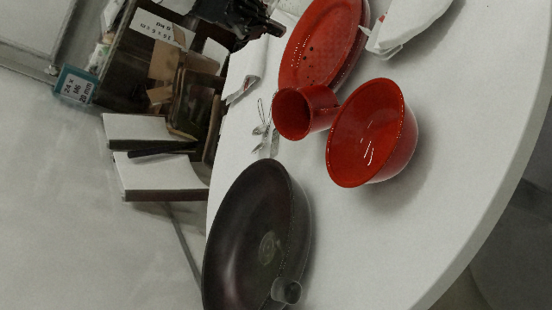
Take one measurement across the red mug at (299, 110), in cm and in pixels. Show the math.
Actual size: about 11.6 cm
Endpoints: (272, 121), (336, 96)
Size in the image = sqrt((336 - 272)^2 + (121 - 96)^2) = 69 px
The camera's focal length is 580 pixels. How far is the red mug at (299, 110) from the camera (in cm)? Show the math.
Depth = focal length * actual size / size in the image = 580 * 11.6 / 69 = 97.5 cm
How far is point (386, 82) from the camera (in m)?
0.802
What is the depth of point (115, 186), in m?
2.103
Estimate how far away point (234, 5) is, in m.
0.982
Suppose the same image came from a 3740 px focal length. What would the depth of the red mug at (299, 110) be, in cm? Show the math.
Depth = focal length * actual size / size in the image = 3740 * 11.6 / 69 = 628.8 cm
